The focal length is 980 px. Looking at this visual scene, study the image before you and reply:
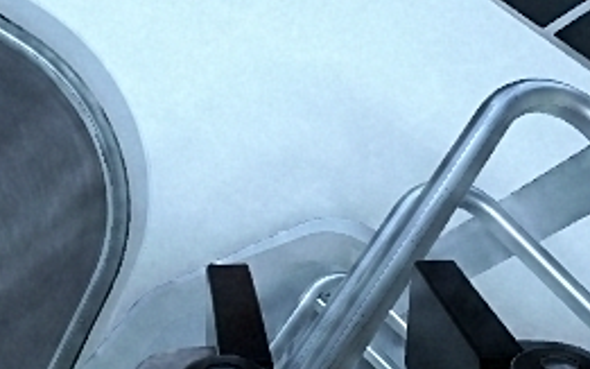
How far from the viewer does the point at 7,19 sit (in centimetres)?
35.5

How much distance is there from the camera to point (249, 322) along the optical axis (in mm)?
143

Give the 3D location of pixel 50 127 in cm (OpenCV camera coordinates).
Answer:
(-9.5, -2.2, 37.6)

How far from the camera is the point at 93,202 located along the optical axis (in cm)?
36.3

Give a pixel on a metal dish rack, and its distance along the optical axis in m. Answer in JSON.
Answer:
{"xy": [331, 345], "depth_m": 0.197}

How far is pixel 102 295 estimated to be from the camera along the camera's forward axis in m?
0.34

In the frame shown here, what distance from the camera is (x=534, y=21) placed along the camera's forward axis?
46.3 centimetres

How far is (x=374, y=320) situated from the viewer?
20.3 centimetres

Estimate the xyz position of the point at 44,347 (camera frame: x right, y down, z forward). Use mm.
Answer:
(-89, 58, 340)

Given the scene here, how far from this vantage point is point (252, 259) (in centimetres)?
34.3

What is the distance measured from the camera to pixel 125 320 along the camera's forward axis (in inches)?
12.34
